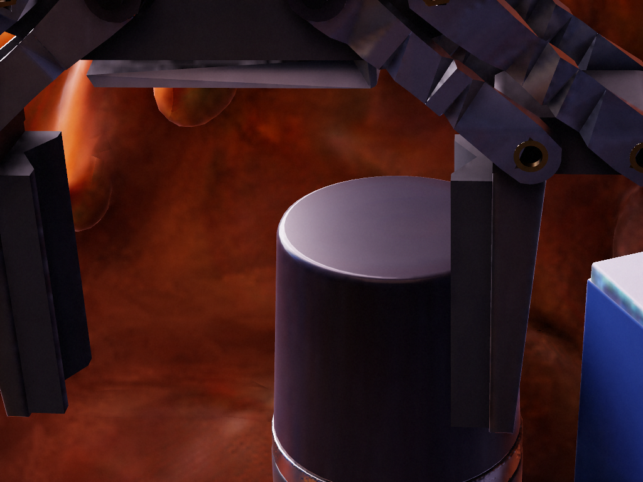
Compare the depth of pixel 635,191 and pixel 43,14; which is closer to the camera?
pixel 43,14

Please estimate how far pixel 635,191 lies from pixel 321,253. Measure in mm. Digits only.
146

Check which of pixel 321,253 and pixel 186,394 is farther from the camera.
pixel 186,394

